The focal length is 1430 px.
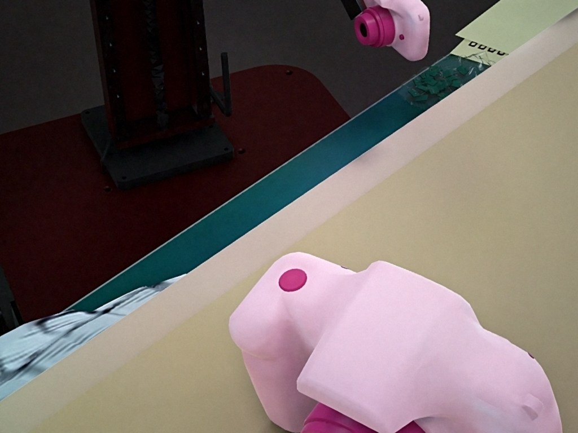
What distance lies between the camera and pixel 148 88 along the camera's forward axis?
195.0cm

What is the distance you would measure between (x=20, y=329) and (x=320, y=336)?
806mm

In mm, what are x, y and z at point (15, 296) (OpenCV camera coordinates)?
(-340, 100, 1779)

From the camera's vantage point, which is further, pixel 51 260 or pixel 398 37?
pixel 51 260

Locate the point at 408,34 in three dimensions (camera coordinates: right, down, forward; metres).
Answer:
(0.102, -0.155, 1.216)

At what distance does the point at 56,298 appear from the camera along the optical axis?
1.774 m

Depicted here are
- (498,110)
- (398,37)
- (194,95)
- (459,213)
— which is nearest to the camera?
(459,213)

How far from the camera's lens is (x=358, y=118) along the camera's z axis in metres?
1.320

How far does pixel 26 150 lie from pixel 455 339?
174.5cm

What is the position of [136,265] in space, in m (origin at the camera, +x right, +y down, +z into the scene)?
(-0.125, 0.040, 1.170)

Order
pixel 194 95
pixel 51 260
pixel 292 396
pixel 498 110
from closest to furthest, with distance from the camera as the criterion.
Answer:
pixel 292 396 < pixel 498 110 < pixel 51 260 < pixel 194 95

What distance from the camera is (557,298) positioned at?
427 millimetres

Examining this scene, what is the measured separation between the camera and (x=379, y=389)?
32.2cm

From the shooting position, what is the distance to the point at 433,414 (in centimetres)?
33.1

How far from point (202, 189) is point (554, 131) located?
1.457m

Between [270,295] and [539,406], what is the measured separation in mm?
73

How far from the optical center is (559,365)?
0.405 meters

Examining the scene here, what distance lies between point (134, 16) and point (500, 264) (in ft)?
4.877

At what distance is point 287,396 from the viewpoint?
374 millimetres

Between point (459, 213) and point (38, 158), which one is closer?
point (459, 213)

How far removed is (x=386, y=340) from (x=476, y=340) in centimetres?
2.1

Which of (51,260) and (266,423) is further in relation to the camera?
(51,260)

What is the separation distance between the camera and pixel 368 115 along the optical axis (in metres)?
1.323
